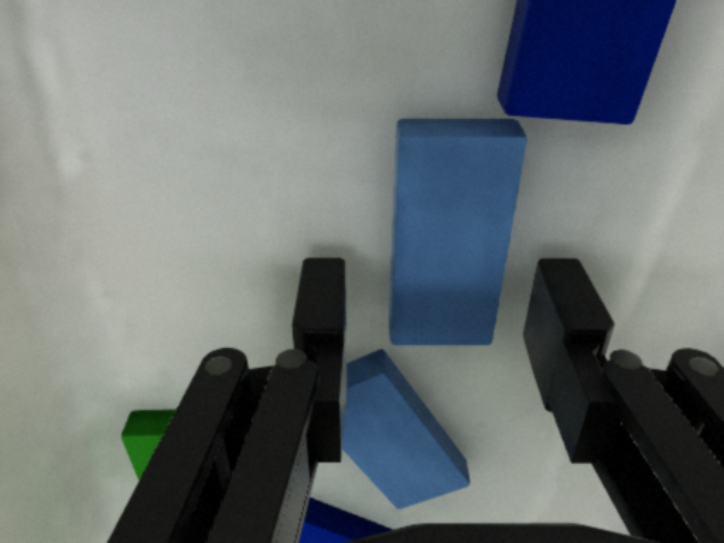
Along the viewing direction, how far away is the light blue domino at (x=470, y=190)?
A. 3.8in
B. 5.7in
A.

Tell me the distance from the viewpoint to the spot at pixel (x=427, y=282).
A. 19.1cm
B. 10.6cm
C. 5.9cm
B.

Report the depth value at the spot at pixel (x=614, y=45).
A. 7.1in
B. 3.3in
B.

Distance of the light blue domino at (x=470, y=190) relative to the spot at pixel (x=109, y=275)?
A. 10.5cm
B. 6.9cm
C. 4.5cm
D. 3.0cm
B.

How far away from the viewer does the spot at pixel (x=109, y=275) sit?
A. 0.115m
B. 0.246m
A.

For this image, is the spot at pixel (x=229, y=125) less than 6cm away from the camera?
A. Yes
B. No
B.

